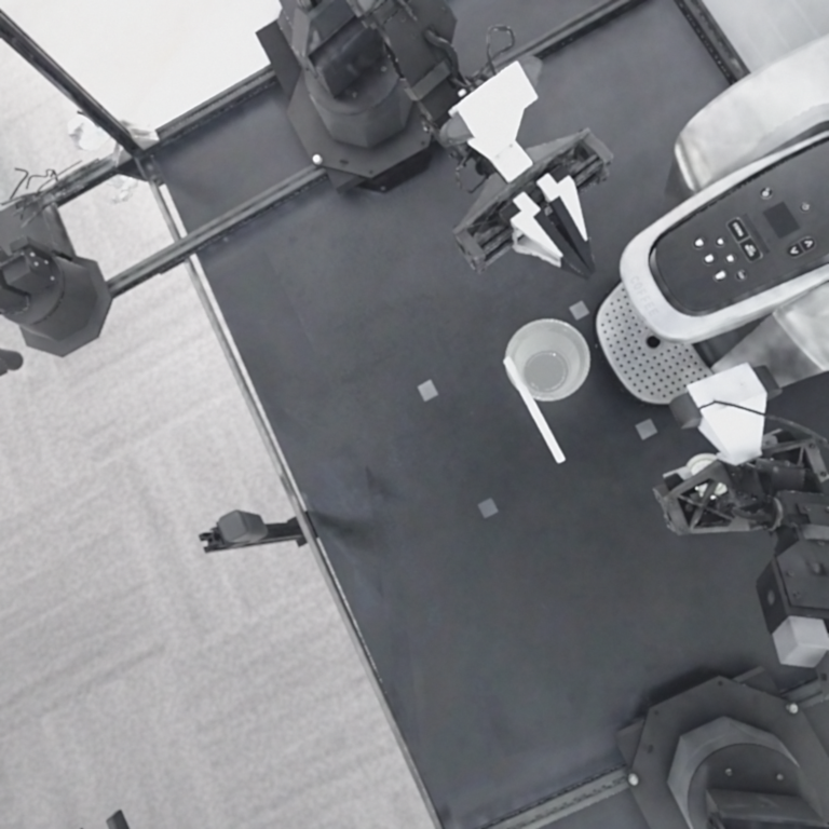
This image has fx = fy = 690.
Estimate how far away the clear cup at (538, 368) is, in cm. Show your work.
Physical size ≈ 9.5 cm
Opposite edges: (518, 389), (576, 331)
Size in pixels = √((576 - 518)² + (389 - 331)²) = 82 px
Depth = focal length · physical size / size in pixels = 690 · 9.5 / 82 = 79.9 cm
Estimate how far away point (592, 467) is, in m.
0.841
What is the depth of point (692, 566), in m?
0.807
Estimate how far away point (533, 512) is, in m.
0.845
